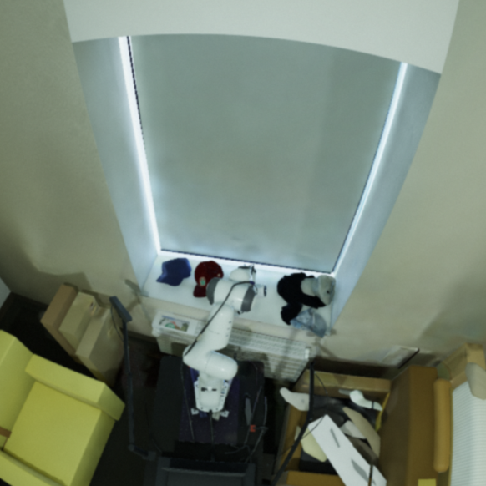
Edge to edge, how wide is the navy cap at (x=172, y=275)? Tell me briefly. Width-wise, the navy cap at (x=172, y=275) comes in at 0.7 feet.
